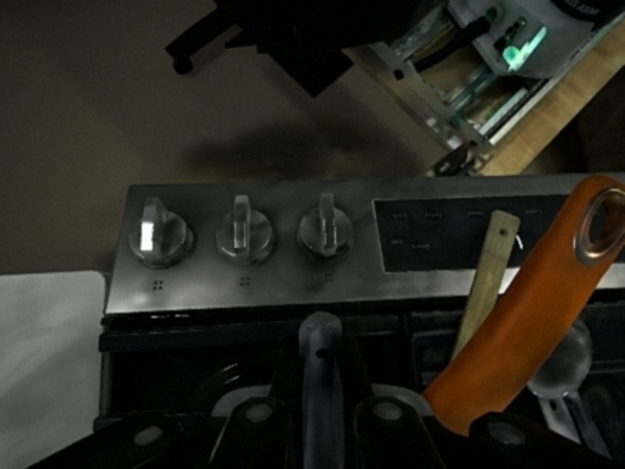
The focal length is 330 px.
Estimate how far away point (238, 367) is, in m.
0.318
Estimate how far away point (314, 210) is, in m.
0.322
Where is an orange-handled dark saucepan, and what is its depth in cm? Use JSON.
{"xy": [509, 335], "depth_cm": 14.5}
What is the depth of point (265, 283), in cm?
30.6
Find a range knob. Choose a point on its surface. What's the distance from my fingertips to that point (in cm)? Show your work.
Where the fingertips would meet: pixel (319, 366), depth: about 10.6 cm
Range knob: pixel (156, 249), depth: about 28.8 cm
Ahead = object depth - fingertip depth = 28.8 - 10.6 = 18.2 cm
Right of the fingertips: about -13.6 cm
Down from the fingertips: about -2.9 cm
Distance = sqrt(ahead^2 + right^2 + down^2) = sqrt(18.2^2 + (-13.6)^2 + (-2.9)^2) = 22.9 cm
